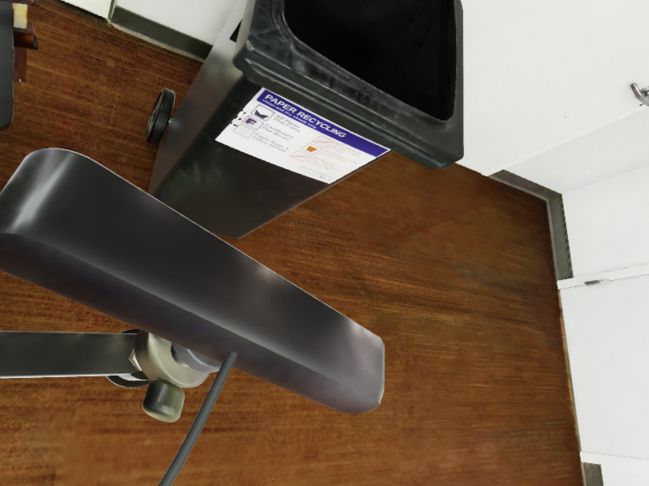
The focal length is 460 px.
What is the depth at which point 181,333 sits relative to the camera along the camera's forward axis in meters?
0.156

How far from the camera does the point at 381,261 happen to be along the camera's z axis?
6.800ft

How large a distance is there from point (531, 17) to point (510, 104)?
505mm

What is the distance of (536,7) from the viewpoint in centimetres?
151.3

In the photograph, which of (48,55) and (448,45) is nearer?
(448,45)

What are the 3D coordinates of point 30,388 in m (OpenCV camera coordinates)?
(-0.799, 0.397, 1.250)

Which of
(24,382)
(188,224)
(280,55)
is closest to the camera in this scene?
(188,224)

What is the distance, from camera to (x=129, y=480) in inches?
52.20

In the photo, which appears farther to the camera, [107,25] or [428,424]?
[428,424]

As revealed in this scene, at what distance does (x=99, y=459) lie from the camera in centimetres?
129.8

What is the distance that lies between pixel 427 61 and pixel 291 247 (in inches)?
38.14

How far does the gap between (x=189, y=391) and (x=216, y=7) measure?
1.290 meters

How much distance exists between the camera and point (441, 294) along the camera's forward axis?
2.239m

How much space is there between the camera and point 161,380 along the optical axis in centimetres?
19.7

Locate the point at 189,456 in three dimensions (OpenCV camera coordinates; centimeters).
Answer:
(-42.0, 66.7, 143.0)

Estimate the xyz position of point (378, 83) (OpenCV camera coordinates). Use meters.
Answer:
(0.139, -0.416, 1.193)

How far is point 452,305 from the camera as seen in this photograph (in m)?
2.262

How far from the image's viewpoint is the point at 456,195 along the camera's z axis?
2495mm

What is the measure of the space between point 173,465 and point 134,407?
1392mm

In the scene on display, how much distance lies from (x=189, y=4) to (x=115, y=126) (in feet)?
1.596

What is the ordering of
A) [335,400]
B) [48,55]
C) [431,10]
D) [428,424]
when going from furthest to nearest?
[428,424] > [48,55] > [431,10] > [335,400]

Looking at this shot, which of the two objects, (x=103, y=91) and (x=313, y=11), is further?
(x=103, y=91)

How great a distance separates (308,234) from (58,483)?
114.5 centimetres
